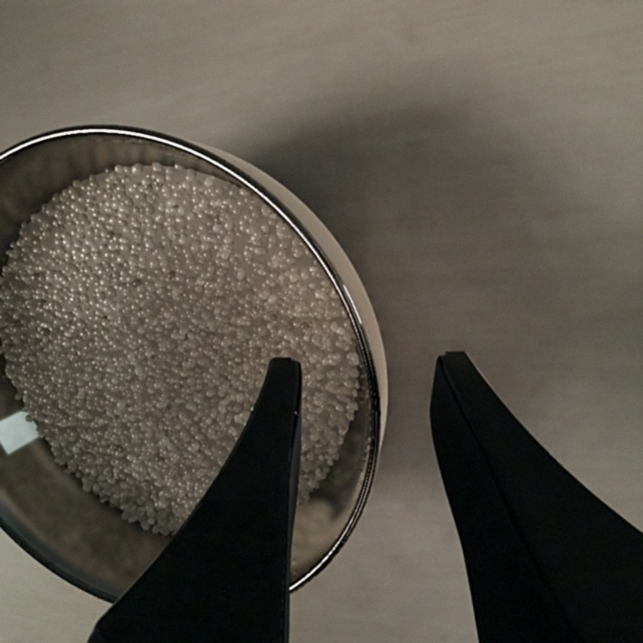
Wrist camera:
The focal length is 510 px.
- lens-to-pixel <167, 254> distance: 0.153 meters
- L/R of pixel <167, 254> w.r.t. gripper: left
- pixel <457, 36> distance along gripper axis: 0.091 meters
